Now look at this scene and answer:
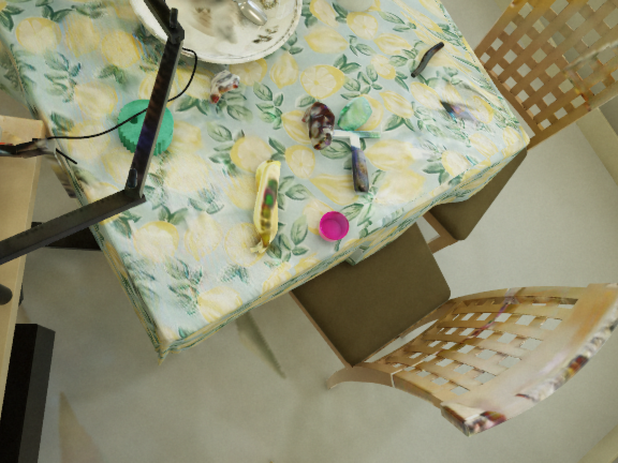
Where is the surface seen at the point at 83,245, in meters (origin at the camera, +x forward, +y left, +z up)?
(1.534, 0.650, -0.042)

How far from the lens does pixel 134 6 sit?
966mm

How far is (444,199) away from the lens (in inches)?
53.62

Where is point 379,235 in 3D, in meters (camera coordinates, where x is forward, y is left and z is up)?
(1.113, -0.154, -0.008)

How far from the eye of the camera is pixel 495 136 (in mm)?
1151

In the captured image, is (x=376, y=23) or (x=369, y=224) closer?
(x=369, y=224)

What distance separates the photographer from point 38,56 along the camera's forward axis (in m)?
0.97

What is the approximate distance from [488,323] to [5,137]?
0.99 m

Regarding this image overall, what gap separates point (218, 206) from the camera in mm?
969

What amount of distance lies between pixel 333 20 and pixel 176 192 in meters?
0.53

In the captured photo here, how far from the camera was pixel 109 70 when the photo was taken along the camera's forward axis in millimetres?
996

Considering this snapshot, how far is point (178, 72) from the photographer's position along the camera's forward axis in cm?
102.5

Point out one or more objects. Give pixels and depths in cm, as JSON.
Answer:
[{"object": "chair", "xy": [402, 302], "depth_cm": 131.7}, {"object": "spoon", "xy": [246, 4], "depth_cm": 106.1}, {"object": "bananas", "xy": [270, 177], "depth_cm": 95.2}, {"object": "small pink cup", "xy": [329, 227], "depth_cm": 100.2}]

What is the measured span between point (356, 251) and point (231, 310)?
0.39 m

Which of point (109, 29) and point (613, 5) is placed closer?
point (109, 29)

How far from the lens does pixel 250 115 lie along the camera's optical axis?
3.391 feet

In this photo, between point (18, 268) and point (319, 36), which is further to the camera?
point (319, 36)

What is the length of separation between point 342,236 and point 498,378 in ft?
1.23
